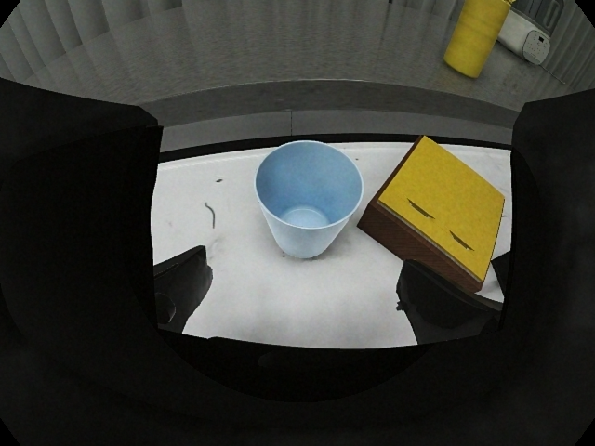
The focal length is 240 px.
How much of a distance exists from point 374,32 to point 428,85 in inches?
6.72

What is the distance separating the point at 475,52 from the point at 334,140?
0.251 meters

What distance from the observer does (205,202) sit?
0.250 metres

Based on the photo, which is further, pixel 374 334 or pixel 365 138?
pixel 365 138

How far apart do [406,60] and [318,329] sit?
334 mm

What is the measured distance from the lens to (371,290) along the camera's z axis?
0.211m

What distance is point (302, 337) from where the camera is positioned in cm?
19.1

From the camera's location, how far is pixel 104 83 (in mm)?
228

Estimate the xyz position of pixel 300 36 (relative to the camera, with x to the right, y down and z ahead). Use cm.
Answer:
(0.4, -25.5, 26.8)

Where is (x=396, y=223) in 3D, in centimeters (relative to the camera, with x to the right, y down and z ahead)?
(8.3, 0.0, 19.3)

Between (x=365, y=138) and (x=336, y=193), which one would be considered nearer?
(x=336, y=193)

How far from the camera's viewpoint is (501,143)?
1.087 feet

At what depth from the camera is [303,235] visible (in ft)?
0.516

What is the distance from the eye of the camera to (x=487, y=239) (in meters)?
0.182

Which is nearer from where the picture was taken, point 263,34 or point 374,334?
point 374,334

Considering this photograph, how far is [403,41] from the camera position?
29.4 centimetres

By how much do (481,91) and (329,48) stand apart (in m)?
0.219
